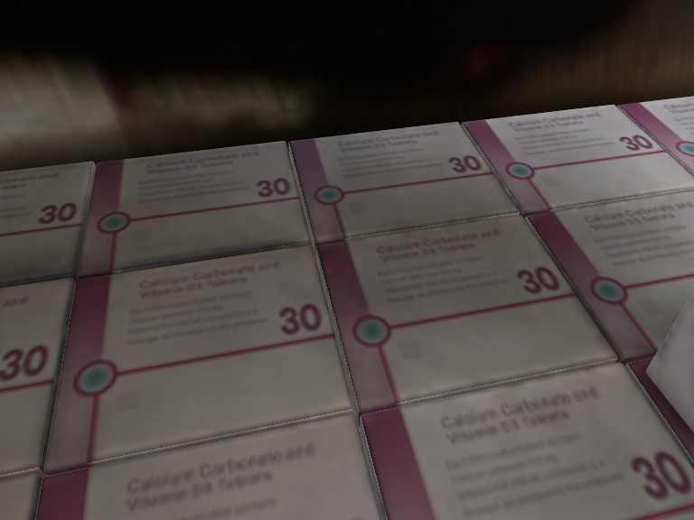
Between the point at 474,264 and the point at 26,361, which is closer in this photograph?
the point at 26,361

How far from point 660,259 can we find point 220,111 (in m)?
0.140

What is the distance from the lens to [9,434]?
10.5 cm

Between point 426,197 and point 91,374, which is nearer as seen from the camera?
point 91,374

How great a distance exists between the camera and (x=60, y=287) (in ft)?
0.431

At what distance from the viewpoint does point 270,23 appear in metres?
0.158

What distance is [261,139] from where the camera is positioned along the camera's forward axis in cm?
18.5

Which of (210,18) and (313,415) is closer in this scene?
(313,415)

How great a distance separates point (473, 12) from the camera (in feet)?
0.547

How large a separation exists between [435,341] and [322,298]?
3.0cm

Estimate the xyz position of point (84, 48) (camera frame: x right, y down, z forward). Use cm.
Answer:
(-7.6, -6.2, 15.2)

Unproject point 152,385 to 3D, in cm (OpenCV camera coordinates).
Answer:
(-4.2, 2.7, 11.3)

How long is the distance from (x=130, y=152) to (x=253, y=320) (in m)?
0.090

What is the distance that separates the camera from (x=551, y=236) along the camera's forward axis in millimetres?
146

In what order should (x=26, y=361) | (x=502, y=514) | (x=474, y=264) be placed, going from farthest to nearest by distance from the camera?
(x=474, y=264) → (x=26, y=361) → (x=502, y=514)

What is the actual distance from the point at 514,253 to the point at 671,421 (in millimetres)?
53

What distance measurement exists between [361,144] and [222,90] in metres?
0.048

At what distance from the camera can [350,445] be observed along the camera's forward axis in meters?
0.104

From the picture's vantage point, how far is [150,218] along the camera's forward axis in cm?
14.9

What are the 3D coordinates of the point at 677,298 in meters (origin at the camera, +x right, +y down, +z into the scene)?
(0.083, 0.010, 0.131)

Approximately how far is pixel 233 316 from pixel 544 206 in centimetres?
9.6

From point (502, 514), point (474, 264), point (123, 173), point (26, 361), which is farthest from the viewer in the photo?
point (123, 173)

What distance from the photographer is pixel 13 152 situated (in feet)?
0.555
